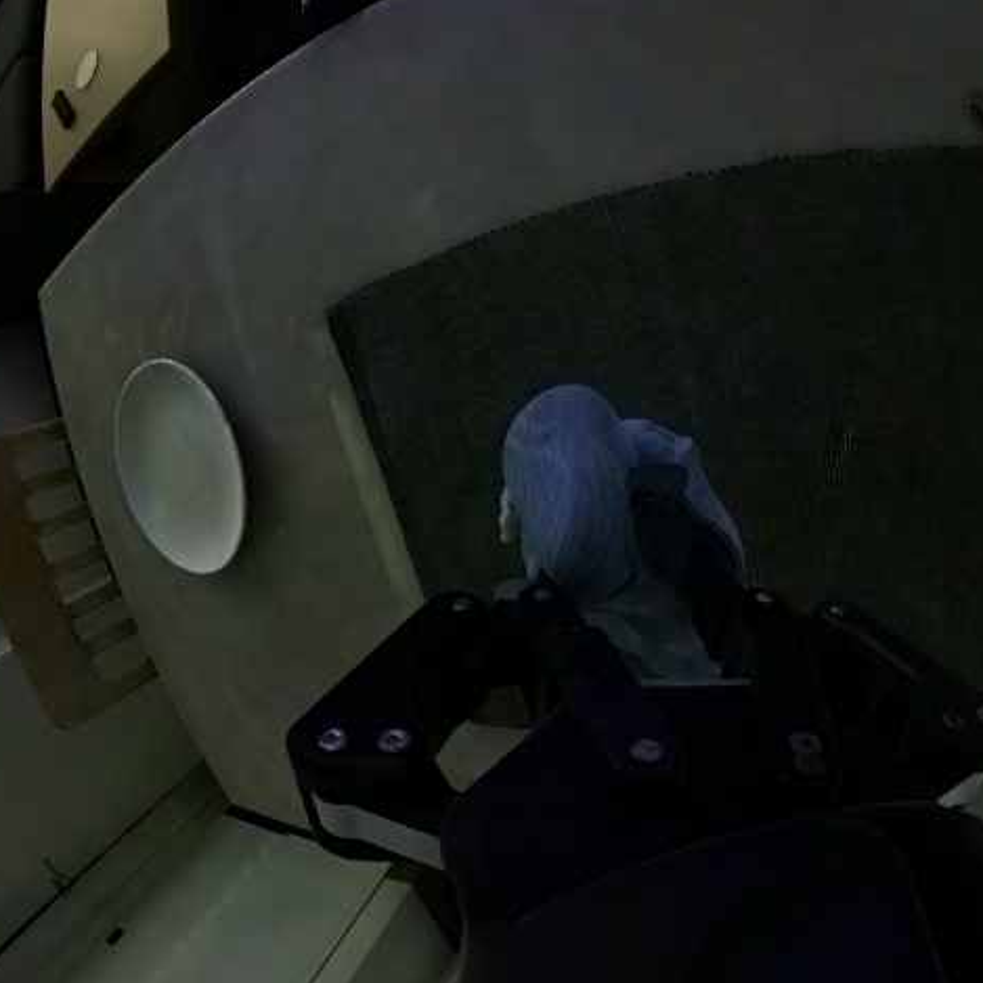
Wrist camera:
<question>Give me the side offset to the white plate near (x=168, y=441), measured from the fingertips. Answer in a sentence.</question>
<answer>Compared with the fingertips, the white plate near (x=168, y=441) sits off to the side by 35.0 centimetres left.</answer>
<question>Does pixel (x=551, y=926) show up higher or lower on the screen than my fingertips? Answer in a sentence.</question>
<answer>In the image, pixel (x=551, y=926) appears lower than the fingertips.</answer>
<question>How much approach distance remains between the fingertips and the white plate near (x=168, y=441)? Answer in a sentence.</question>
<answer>The forward offset of the white plate near (x=168, y=441) from the gripper's fingertips along the approach axis is 26.1 centimetres.</answer>
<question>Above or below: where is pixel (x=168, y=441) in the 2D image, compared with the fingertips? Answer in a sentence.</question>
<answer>Pixel (x=168, y=441) appears above the fingertips in the 2D image.</answer>
